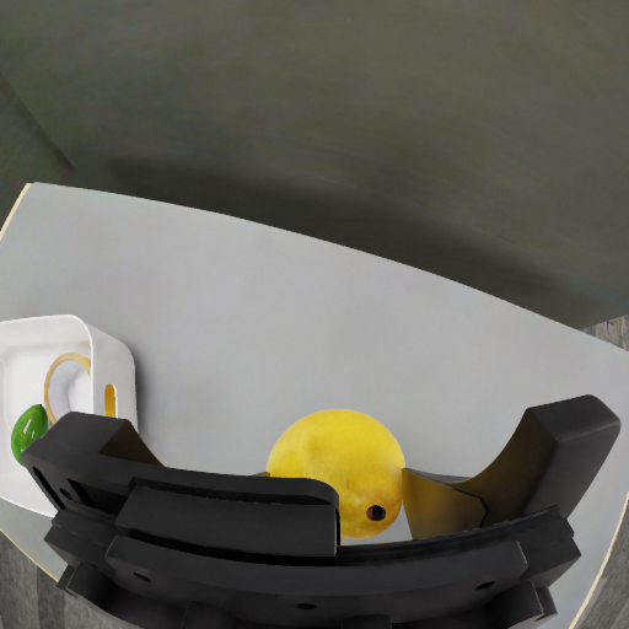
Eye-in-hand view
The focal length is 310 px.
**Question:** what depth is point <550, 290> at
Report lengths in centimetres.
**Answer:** The camera is 59.3 centimetres from point <550, 290>.

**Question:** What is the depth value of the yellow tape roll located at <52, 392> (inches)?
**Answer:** Maybe 10.6 inches.

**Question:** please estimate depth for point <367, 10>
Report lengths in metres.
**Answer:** About 0.215 metres.

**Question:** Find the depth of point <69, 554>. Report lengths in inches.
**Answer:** Depth: 1.1 inches.

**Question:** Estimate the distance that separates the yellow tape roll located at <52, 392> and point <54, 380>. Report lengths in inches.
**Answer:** Looks like 0.6 inches.

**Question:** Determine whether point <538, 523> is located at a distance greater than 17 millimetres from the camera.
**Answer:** Yep.

